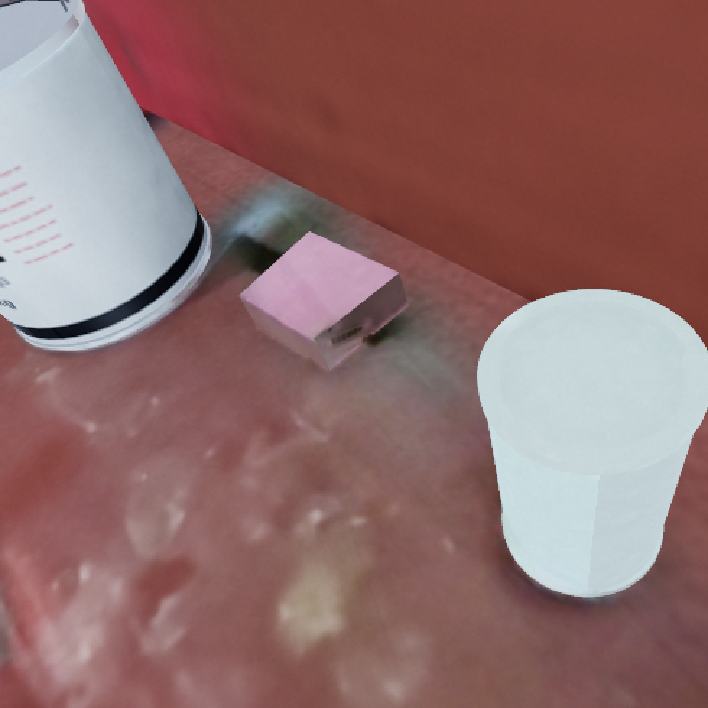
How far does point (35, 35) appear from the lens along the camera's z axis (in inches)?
10.30

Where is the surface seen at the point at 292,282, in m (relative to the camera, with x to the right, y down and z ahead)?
(-0.026, -0.031, 0.274)

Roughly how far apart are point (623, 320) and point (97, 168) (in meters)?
0.226

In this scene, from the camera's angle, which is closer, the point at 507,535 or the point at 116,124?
the point at 507,535

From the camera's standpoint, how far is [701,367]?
4.77 inches

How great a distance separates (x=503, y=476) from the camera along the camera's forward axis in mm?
148

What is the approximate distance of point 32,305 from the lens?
0.294 meters

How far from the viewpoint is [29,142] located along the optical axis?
248 millimetres

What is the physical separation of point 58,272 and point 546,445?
9.47 inches

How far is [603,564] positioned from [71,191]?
0.812 feet

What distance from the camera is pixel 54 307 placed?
294mm

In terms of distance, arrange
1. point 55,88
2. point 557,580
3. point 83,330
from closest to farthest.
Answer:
point 557,580 → point 55,88 → point 83,330

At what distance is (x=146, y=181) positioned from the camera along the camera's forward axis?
11.53 inches

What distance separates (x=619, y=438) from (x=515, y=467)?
25 mm

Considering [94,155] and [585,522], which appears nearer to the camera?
[585,522]

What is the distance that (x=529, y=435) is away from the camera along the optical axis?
0.400 feet

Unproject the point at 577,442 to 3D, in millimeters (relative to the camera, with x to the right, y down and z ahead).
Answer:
(47, 19, 121)
